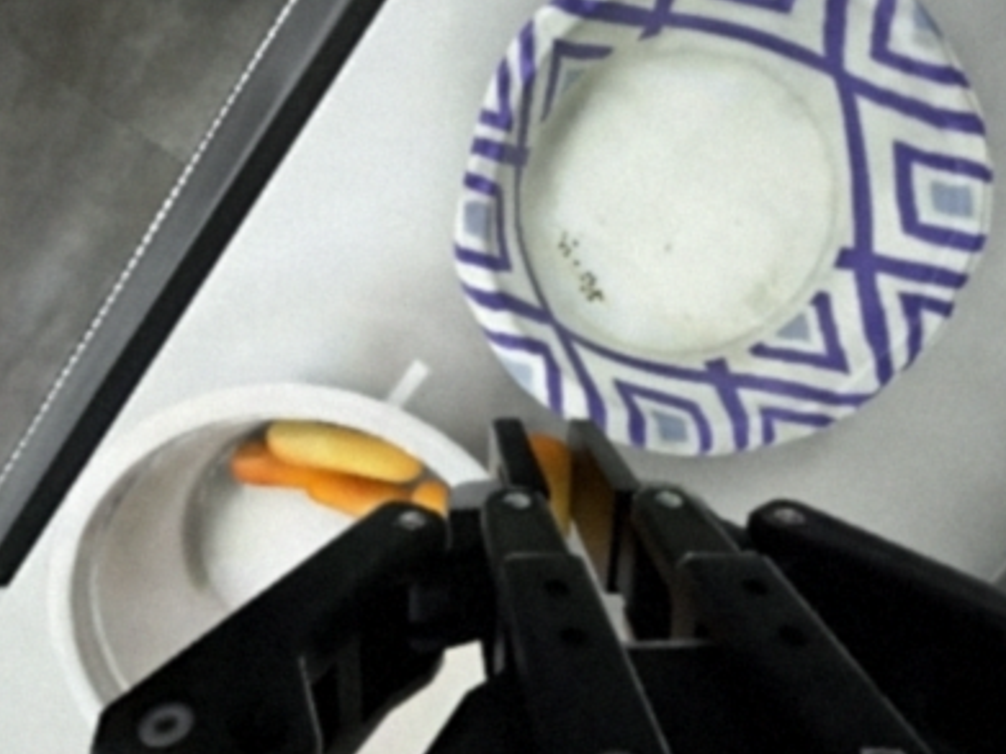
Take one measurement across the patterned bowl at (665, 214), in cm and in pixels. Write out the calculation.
Actual span ≈ 14.9 cm
Edge pixels: (504, 364), (933, 20)
Apparent span = √((933 - 504)² + (364 - 20)²) = 550 px
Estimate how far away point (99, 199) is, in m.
1.116
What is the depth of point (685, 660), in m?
0.087
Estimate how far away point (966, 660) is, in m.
0.093
